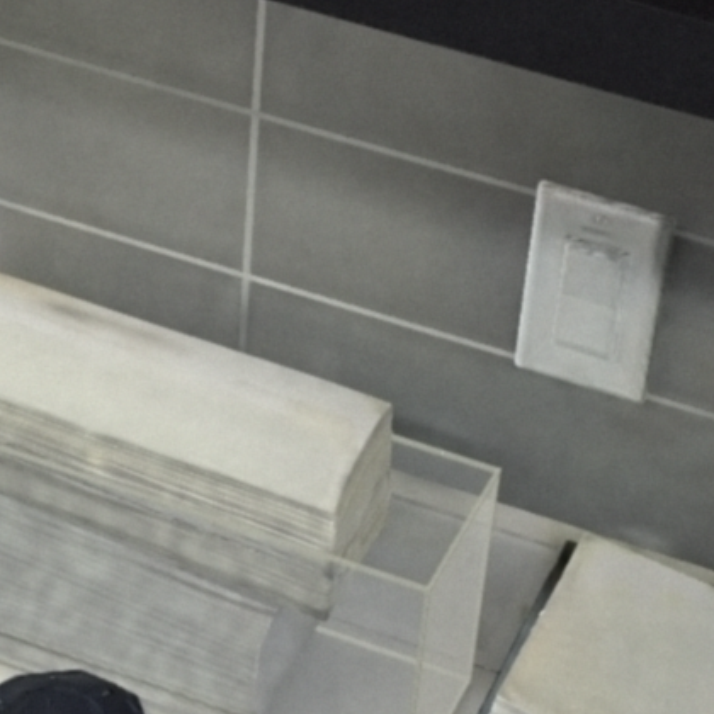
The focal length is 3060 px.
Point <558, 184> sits 1.50 m from the camera.
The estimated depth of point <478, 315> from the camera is 1.57 m.
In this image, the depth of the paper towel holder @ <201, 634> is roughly 1.58 m.
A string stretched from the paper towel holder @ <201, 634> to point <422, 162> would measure 0.27 m.
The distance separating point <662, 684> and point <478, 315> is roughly 0.21 m.
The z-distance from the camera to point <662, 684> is 1.50 m.
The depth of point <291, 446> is 1.52 m.
